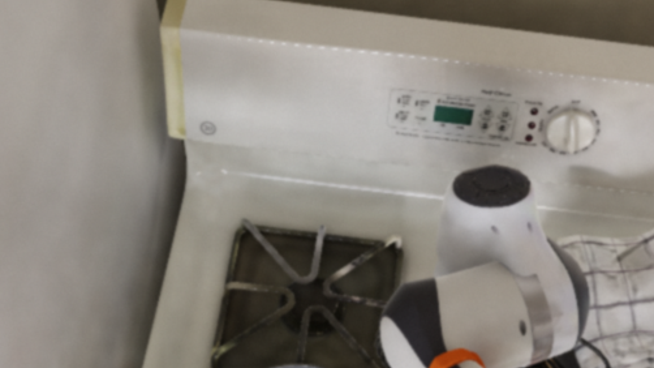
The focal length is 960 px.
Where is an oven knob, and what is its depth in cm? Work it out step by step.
Location: (577, 133)
Edges: (550, 142), (592, 120)
Size in pixels = √((592 - 550)² + (142 - 120)²) = 47 px
Real size ≈ 5.4 cm
Depth = focal length × real size / size in pixels = 960 × 5.4 / 47 = 110.3 cm
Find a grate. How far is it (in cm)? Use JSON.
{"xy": [231, 343], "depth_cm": 113.5}
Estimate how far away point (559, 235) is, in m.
1.29
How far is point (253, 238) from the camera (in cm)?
125.6
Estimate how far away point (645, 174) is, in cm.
115.1
